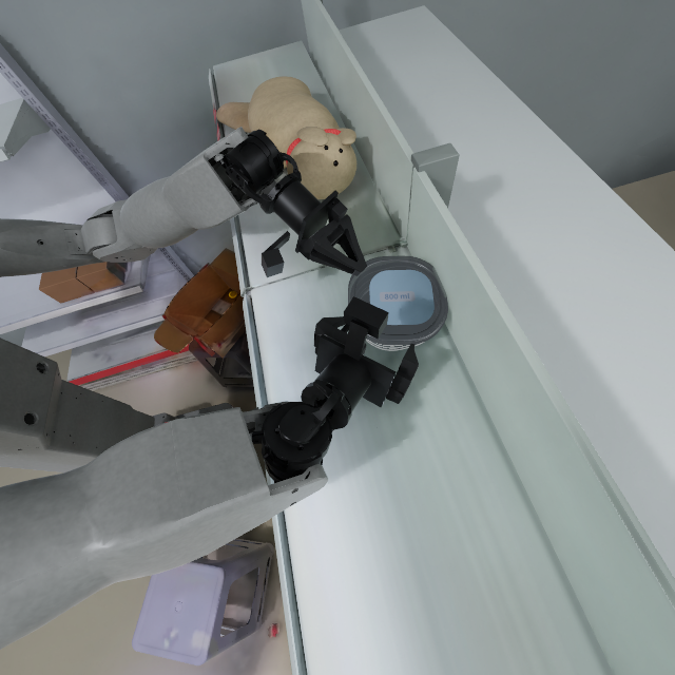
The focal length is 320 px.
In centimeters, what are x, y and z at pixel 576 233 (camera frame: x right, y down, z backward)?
(40.2, -17.5, -54.0)

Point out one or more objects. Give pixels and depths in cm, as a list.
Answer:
- open brown cardboard carton (192, 315): 160.0 cm

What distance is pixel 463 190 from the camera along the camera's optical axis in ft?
2.033

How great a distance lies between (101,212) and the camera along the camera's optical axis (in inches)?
25.52

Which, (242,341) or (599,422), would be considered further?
(242,341)

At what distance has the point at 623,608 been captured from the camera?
0.266 metres

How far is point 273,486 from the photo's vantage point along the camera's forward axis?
0.268 metres

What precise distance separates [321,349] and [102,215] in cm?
59.1

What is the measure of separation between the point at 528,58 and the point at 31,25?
1.857 meters

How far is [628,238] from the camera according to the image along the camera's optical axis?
52.3 centimetres

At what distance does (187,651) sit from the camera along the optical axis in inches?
41.95

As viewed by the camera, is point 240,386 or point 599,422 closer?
point 599,422

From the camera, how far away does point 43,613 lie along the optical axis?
0.207m

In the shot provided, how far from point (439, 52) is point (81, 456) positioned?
1439 millimetres

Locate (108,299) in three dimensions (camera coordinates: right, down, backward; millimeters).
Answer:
(-1034, -173, -1446)

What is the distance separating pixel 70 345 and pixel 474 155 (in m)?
2.067

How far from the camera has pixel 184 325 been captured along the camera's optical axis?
1553mm

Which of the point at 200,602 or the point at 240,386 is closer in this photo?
the point at 200,602
